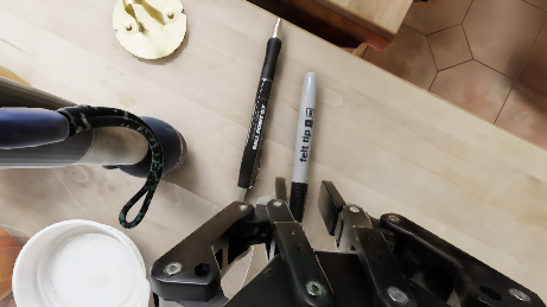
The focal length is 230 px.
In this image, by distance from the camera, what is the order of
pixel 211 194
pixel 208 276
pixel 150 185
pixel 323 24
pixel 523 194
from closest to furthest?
pixel 208 276 → pixel 150 185 → pixel 211 194 → pixel 523 194 → pixel 323 24

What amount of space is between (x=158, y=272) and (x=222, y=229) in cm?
3.0

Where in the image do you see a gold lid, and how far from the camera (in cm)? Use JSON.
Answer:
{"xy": [141, 12], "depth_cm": 17.8}

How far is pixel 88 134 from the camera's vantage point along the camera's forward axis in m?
0.081

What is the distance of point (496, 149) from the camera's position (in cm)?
20.1

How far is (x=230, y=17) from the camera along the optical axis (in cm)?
18.8

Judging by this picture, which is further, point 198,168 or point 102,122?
point 198,168

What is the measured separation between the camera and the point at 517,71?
1212mm

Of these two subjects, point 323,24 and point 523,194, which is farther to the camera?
point 323,24

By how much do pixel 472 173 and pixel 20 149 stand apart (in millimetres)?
272

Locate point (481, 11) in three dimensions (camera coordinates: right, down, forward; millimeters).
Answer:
(978, -668, 1212)

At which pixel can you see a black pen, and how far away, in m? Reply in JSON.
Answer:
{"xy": [246, 174], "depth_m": 0.171}

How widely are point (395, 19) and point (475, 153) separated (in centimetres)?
15.5

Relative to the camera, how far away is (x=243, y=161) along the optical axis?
0.173 metres

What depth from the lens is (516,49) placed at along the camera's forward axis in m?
1.217

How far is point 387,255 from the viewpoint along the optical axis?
0.087 meters

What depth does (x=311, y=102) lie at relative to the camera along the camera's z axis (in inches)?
7.01

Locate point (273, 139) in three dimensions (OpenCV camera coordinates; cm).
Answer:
(-0.2, -1.0, 18.6)

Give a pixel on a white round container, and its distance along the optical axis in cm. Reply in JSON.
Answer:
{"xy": [75, 298], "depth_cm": 16.1}

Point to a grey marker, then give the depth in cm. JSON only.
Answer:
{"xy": [310, 82], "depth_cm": 17.9}

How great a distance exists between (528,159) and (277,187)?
21.5 centimetres
